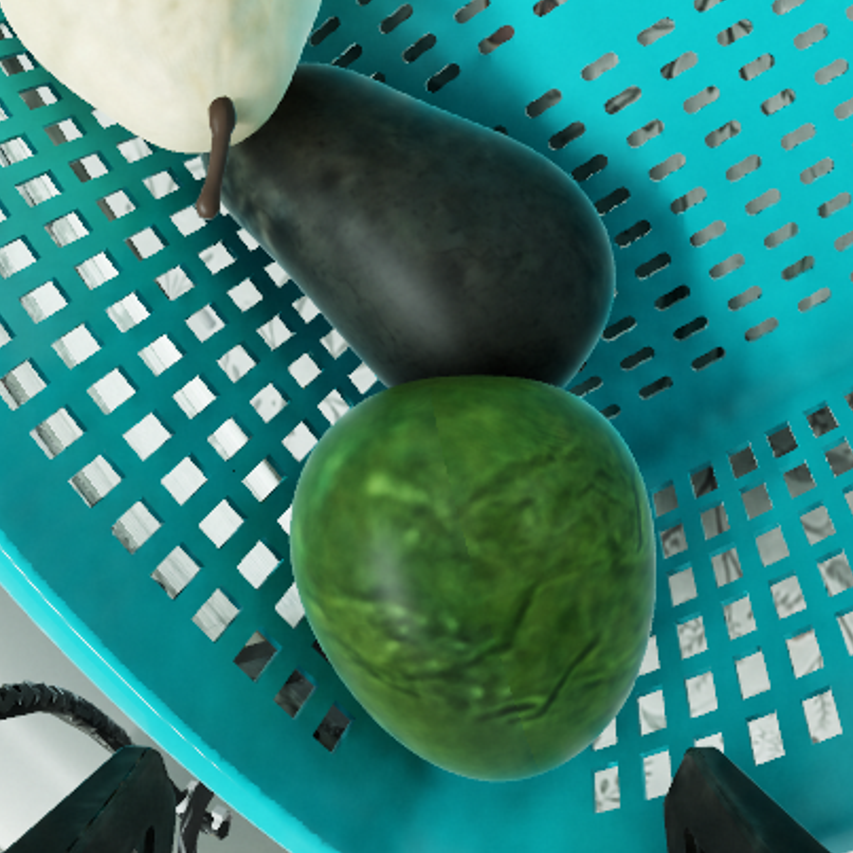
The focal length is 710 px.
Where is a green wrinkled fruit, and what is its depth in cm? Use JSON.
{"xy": [434, 564], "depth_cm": 9.2}
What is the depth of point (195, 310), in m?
0.14
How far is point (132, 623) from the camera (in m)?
0.11
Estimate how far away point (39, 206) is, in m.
0.12
